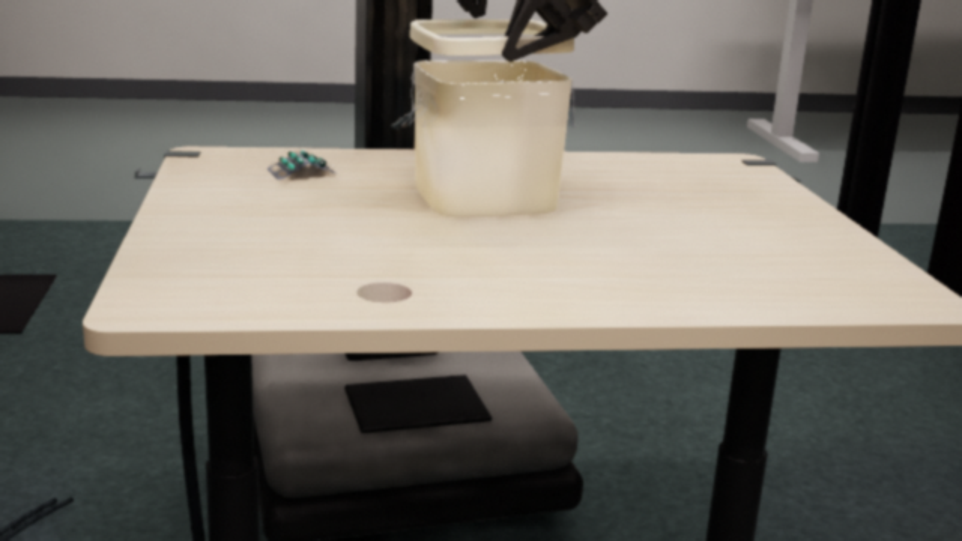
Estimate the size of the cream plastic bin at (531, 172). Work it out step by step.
Real size ≈ 17.7 cm
Edges: (414, 171), (561, 171)
Size in the image = 561 - 414 = 147 px
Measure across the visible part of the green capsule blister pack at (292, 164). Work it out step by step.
Real size ≈ 7.4 cm
Edges: (267, 167), (325, 161)
Size in the image = √((325 - 267)² + (167 - 161)²) = 58 px
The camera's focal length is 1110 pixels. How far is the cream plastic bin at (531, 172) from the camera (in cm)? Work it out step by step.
Distance from the camera = focal length × real size / size in the image = 1110 × 17.7 / 147 = 133.7 cm
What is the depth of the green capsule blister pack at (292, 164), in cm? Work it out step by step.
Distance from the camera = focal length × real size / size in the image = 1110 × 7.4 / 58 = 141.6 cm
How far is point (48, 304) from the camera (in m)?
2.490
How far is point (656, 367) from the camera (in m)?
2.331
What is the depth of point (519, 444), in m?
1.651
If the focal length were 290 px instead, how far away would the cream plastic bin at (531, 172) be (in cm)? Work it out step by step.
Distance from the camera = focal length × real size / size in the image = 290 × 17.7 / 147 = 34.9 cm
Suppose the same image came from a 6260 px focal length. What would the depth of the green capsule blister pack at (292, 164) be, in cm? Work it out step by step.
Distance from the camera = focal length × real size / size in the image = 6260 × 7.4 / 58 = 798.7 cm
